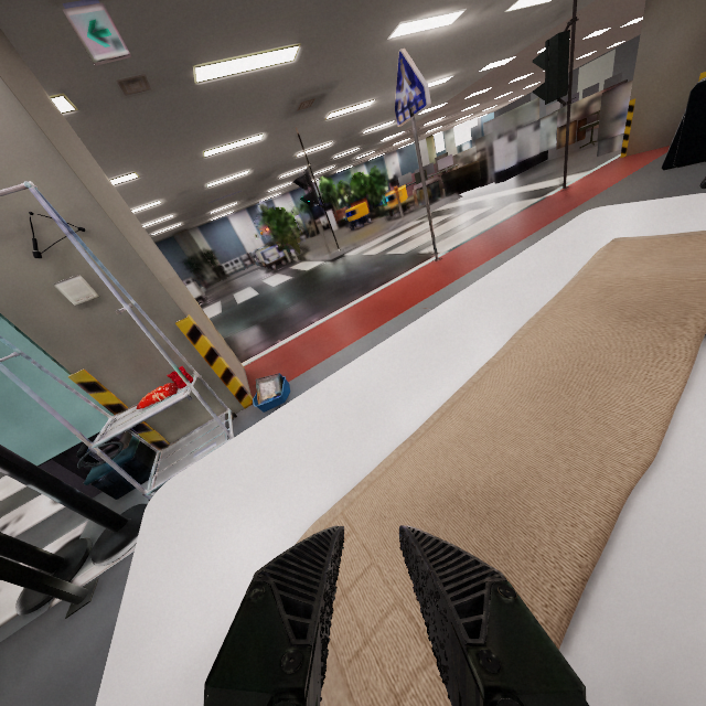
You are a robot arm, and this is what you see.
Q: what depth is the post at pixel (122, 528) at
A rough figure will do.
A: about 135 cm
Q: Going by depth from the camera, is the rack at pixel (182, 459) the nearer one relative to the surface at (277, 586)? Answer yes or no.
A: no
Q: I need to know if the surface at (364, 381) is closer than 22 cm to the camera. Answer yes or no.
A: no
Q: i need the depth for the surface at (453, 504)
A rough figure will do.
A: about 22 cm
